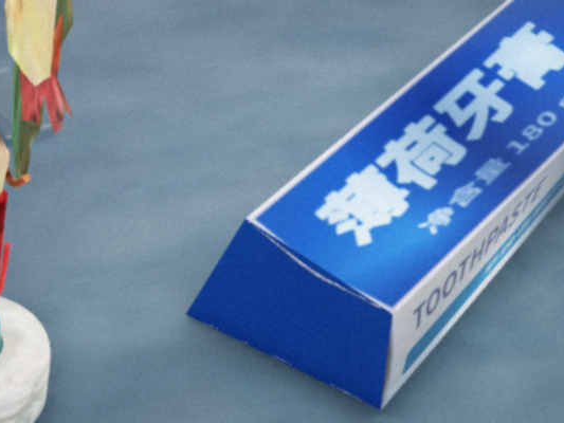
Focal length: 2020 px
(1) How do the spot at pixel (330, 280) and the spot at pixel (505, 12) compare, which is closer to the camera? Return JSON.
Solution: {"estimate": "spot at pixel (330, 280)"}
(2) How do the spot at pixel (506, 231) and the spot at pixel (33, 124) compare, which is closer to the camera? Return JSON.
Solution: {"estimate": "spot at pixel (33, 124)"}
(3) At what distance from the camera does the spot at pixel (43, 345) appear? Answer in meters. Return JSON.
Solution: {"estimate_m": 0.500}
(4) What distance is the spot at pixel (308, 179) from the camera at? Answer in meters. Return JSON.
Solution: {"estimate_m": 0.524}
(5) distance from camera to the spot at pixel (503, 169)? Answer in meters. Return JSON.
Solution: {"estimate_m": 0.539}
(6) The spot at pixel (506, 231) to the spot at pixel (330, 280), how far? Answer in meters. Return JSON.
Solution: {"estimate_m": 0.067}
